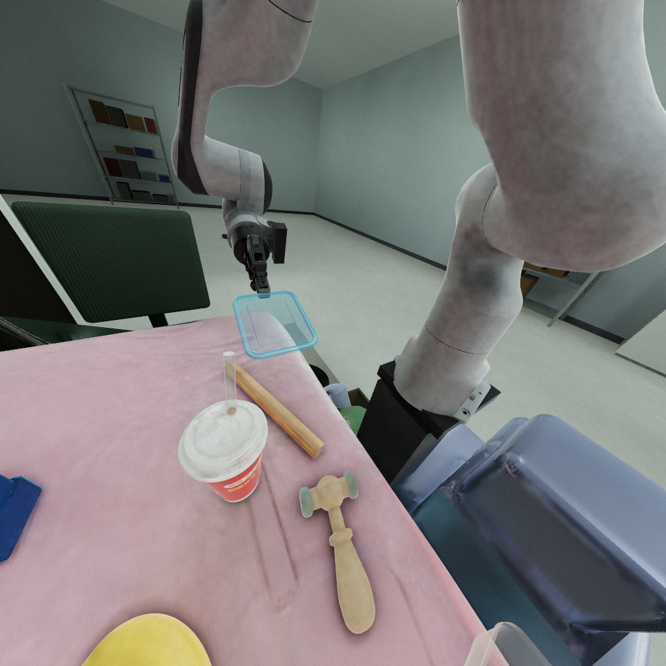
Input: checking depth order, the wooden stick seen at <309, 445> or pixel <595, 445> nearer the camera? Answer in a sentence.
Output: Looking at the wooden stick seen at <309, 445> and pixel <595, 445>, what sits nearer the lens is the wooden stick seen at <309, 445>.
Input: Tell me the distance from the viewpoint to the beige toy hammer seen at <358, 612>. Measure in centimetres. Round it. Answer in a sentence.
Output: Along the camera's viewing axis, the beige toy hammer seen at <358, 612> is 19 cm out.
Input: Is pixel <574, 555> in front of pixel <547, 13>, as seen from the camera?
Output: No.
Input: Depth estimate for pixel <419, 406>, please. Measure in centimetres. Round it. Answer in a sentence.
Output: The image puts pixel <419, 406> at a depth of 39 cm.
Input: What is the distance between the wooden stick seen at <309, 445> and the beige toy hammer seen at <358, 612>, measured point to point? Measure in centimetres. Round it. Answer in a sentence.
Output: Taking depth into account, the wooden stick seen at <309, 445> and the beige toy hammer seen at <358, 612> are 16 cm apart.
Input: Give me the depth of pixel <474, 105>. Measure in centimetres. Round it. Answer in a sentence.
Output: The camera is separated from pixel <474, 105> by 21 cm.
